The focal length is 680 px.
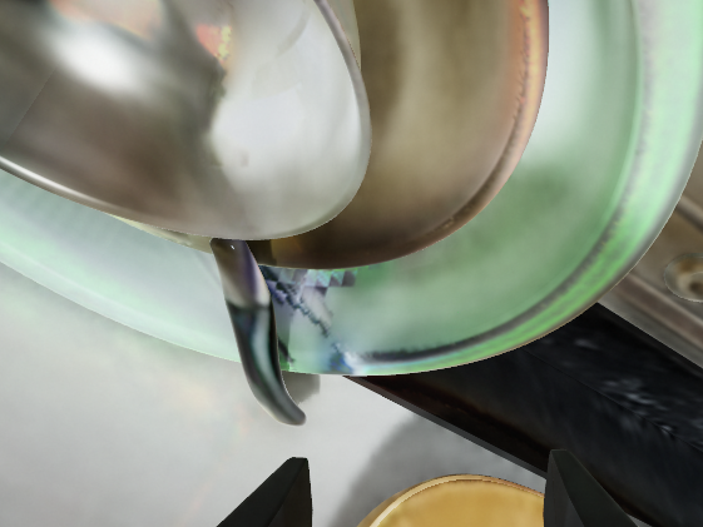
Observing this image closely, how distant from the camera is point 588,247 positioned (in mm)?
182

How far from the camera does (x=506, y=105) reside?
169 mm

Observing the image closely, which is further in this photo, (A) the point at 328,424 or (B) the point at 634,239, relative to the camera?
(A) the point at 328,424

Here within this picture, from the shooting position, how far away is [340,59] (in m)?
0.18

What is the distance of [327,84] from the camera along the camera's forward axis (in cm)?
19.5

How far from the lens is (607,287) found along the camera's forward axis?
190mm

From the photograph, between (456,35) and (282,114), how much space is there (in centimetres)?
6.1

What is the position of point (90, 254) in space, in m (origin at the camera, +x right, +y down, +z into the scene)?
(-0.104, -0.004, 0.294)

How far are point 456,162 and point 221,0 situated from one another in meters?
0.09

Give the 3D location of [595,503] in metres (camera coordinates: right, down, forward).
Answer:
(0.032, 0.031, 0.084)

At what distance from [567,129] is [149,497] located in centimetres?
21.1

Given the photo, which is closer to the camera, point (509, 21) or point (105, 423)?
point (509, 21)

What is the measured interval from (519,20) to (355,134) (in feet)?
0.15

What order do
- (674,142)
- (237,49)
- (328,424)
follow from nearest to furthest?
(674,142), (237,49), (328,424)

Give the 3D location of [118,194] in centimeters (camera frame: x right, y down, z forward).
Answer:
(-7.4, -2.3, 23.5)

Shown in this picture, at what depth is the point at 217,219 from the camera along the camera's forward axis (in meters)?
0.23

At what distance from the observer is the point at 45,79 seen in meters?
0.23

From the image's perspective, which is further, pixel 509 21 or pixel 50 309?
pixel 50 309

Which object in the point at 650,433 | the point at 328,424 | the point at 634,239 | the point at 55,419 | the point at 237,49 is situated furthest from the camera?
the point at 650,433

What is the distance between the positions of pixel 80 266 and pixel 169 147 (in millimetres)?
84

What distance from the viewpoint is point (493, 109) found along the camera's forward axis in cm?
17.9

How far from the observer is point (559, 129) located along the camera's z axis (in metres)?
0.21
